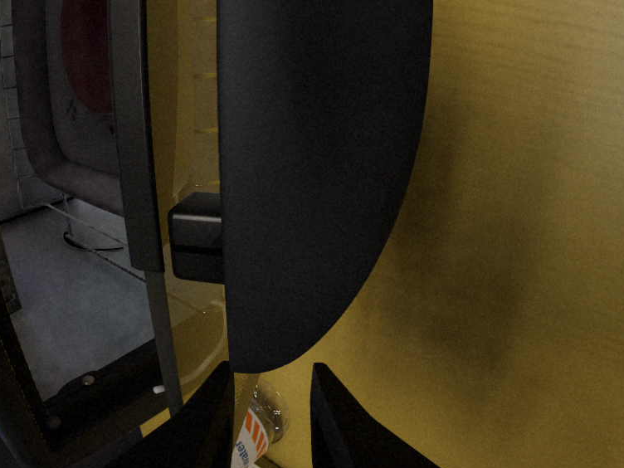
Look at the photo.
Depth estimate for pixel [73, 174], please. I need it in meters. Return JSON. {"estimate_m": 0.208}
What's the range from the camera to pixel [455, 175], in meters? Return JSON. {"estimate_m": 0.198}
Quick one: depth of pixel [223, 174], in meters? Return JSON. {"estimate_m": 0.060}
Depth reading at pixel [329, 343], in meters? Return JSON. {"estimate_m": 0.280}
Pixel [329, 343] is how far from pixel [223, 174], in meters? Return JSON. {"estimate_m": 0.236}
